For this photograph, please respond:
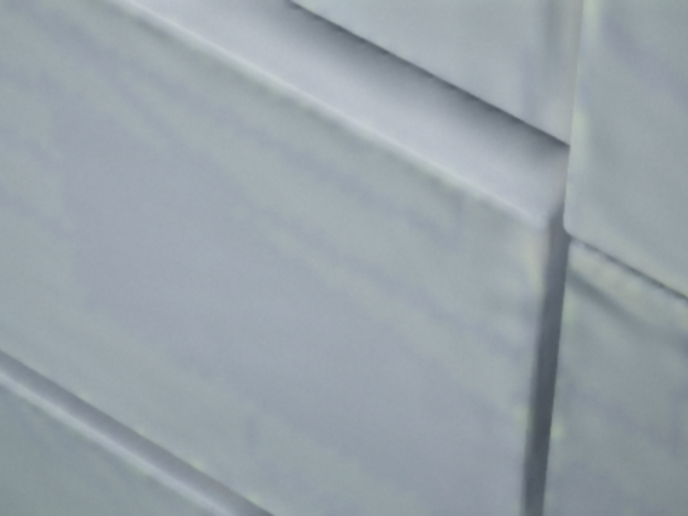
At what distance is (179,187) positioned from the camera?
1.441 ft

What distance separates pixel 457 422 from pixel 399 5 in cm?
8.6

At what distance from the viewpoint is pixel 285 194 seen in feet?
1.377

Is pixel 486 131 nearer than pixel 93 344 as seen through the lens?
Yes

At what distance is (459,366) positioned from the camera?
0.425 m

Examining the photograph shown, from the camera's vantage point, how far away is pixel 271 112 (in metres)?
0.405

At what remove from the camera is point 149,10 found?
0.407m

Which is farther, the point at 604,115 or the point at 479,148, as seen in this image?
the point at 479,148

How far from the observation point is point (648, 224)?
0.360 m

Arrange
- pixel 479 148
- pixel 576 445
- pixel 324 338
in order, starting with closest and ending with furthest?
pixel 479 148 → pixel 576 445 → pixel 324 338

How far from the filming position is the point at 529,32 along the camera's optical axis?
1.214ft

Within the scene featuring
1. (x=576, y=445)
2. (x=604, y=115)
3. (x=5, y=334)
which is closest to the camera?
(x=604, y=115)

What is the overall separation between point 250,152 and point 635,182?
84 mm

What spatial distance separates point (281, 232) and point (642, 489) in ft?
0.240

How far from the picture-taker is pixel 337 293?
0.432 metres

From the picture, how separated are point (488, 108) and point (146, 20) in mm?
57

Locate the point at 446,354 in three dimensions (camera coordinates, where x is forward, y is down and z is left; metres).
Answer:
(0.425, 0.016, -0.017)

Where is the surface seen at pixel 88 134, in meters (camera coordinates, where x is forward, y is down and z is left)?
(0.446, -0.021, 0.044)

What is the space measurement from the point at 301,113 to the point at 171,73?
0.027 m

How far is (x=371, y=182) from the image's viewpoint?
15.80 inches

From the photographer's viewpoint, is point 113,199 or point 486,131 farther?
point 113,199

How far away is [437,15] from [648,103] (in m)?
0.050

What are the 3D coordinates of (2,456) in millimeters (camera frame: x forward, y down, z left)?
(565, 44, 75)
